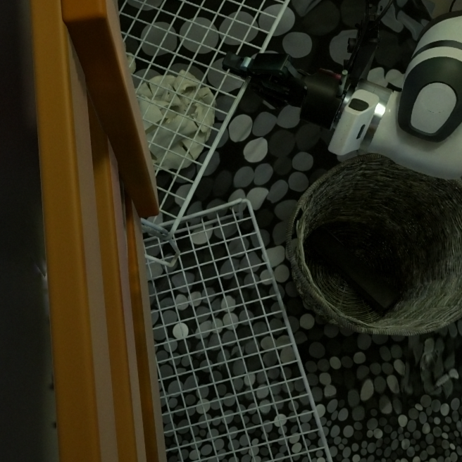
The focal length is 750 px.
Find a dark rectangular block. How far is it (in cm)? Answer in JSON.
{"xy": [351, 272], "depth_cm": 132.4}
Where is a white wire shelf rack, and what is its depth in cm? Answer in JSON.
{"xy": [196, 215], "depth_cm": 124.7}
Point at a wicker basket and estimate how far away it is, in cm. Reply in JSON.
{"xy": [423, 298], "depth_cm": 123.4}
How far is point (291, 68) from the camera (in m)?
0.999
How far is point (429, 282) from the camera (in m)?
1.244
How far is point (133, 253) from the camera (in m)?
0.681
